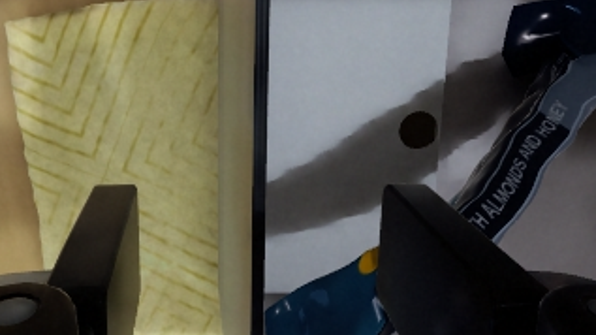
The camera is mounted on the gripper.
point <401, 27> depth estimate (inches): 7
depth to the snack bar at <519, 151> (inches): 6
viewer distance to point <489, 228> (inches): 6
